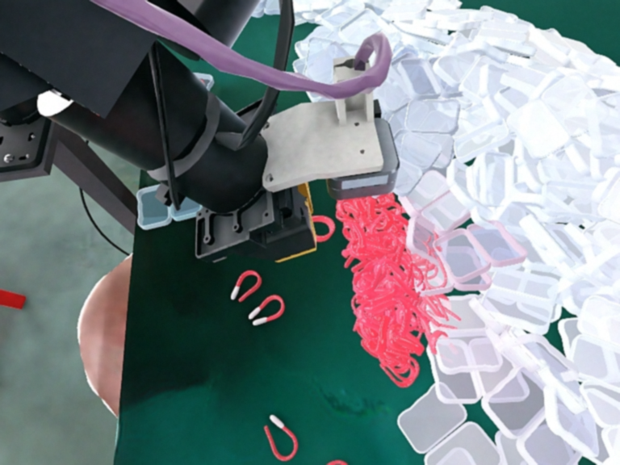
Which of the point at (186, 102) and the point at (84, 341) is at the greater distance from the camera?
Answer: Of the point at (186, 102) and the point at (84, 341), the more distant from the viewpoint is the point at (84, 341).
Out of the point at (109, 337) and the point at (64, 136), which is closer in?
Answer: When the point at (109, 337) and the point at (64, 136) are compared by distance to the camera, the closer is the point at (64, 136).
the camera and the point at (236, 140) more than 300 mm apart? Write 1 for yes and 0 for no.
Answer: 0
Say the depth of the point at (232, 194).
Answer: Seen from the camera, the point at (232, 194) lies at a depth of 214 mm.
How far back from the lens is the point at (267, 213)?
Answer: The depth of the point at (267, 213) is 215 mm.
